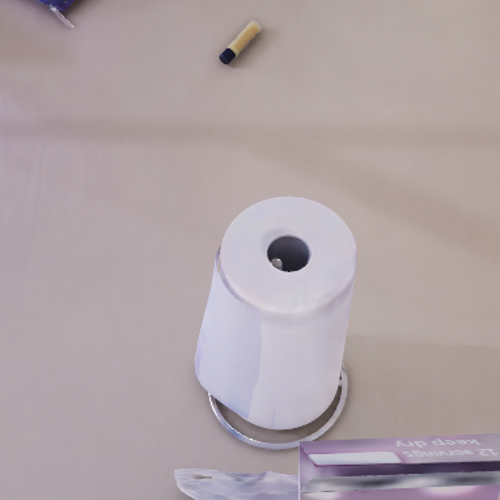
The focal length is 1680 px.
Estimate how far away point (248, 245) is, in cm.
163.3
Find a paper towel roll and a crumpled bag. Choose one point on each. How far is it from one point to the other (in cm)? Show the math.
Paper towel roll: pixel (253, 329), depth ≈ 164.5 cm
Crumpled bag: pixel (250, 499), depth ≈ 171.7 cm
Difference across the image ≈ 17.5 cm
Depth difference = 171.7 − 164.5 = 7.2 cm
Straight-line distance = √(difference across the image² + depth difference²) = √(17.5² + 7.2²) = 18.9 cm
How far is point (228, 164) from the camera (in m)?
2.022
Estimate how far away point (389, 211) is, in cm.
199.7
